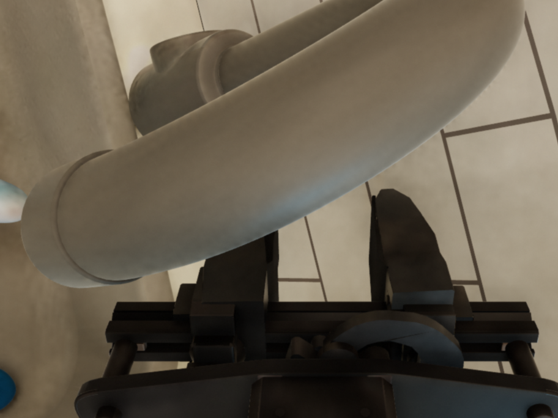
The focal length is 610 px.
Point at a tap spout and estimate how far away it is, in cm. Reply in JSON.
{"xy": [251, 171], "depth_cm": 8.8}
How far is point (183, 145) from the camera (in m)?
0.09
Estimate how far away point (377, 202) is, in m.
0.17
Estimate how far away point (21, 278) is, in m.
0.27
